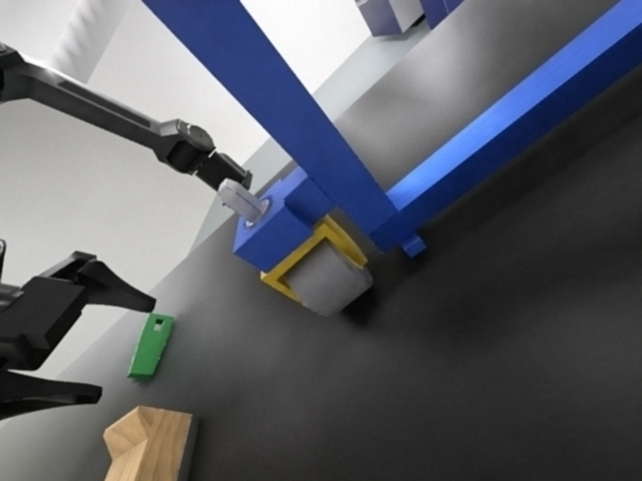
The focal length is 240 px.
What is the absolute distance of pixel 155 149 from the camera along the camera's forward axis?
46.9cm

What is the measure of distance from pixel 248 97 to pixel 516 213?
3.99 inches

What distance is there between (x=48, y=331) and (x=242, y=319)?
0.158m

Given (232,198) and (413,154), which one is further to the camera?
(413,154)

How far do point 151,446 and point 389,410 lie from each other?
0.124 m

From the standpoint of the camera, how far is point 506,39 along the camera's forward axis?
158 mm

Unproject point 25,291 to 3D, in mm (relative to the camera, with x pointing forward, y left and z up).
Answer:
(200, 249, -43)

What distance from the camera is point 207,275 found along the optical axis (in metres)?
0.287

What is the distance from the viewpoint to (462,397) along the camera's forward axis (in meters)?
0.071

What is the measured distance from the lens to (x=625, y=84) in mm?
91

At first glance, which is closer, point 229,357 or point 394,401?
point 394,401

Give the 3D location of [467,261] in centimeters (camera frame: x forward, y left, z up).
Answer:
(9.2, -5.7, -0.8)

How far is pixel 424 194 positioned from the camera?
0.092 m

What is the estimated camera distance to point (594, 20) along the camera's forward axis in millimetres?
118

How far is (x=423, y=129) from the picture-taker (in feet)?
0.533

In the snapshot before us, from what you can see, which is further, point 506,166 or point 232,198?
point 506,166

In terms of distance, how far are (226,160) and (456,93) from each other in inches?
19.50
